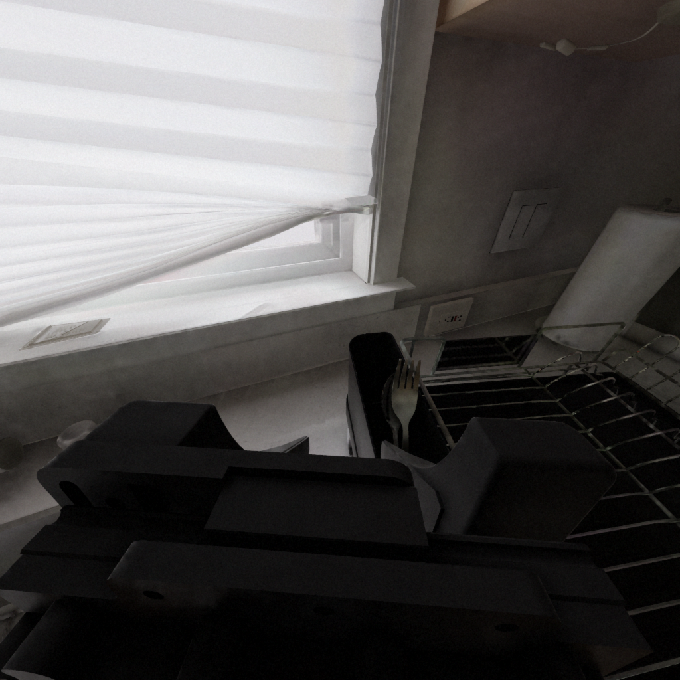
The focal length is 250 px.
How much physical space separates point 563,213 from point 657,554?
0.639 meters

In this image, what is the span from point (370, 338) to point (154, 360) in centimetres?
35.1

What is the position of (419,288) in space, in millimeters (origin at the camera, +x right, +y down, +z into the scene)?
(176, -114, 549)

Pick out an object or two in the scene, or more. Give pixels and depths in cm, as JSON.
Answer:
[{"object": "fork", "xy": [408, 404], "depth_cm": 23.4}]

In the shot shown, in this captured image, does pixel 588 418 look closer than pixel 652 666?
No

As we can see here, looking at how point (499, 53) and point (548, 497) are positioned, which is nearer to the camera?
point (548, 497)

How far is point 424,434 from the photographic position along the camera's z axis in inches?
9.39

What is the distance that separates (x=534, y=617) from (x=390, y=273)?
47.7 cm

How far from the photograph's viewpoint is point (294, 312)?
0.444 metres

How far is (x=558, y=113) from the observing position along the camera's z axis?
42.9 cm

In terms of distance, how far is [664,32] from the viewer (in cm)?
30.8

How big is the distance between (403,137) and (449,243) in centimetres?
22.8

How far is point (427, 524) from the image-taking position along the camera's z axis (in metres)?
0.071

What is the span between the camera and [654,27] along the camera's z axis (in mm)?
294

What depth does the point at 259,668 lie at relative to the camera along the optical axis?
31 mm

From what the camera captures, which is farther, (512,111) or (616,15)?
(512,111)

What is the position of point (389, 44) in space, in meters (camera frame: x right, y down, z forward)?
(0.058, -0.347, 0.292)

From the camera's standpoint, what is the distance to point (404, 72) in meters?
0.302
